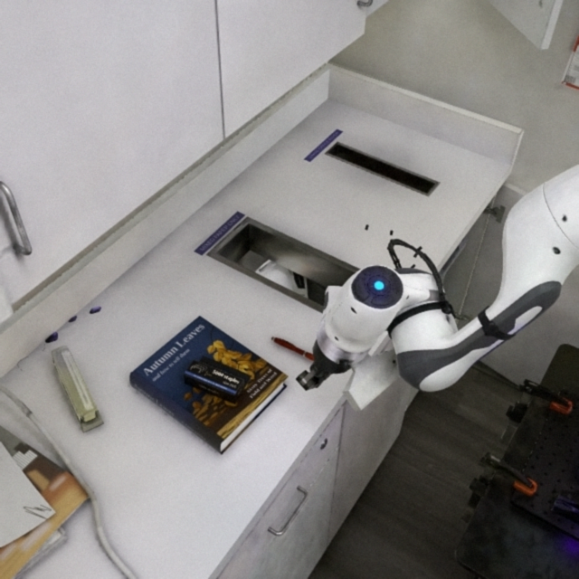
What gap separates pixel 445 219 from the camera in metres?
1.725

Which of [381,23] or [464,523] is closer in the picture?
[381,23]

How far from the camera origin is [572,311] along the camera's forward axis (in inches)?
77.92

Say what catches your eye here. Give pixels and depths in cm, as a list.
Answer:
- magazine (68, 488): 119.8 cm
- thick book (166, 388): 131.4 cm

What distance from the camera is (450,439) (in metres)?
2.294

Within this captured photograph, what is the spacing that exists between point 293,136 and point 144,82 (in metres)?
1.082

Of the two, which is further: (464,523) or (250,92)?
(464,523)

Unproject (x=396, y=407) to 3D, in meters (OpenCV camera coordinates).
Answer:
(0.299, 0.330, 1.940)

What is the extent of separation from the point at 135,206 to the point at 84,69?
23.7 cm

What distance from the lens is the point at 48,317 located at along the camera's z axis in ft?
4.669

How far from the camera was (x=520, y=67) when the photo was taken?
172.5 centimetres

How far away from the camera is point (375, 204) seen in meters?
1.758

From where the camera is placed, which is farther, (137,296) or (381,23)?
(381,23)

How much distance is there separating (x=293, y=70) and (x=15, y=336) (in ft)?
2.425

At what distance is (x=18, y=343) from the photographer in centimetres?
137.8

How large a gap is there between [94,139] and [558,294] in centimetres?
62.4

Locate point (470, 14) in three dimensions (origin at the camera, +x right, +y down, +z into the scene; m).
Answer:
(0.448, -0.678, 1.714)

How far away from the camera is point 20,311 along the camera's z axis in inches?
53.69
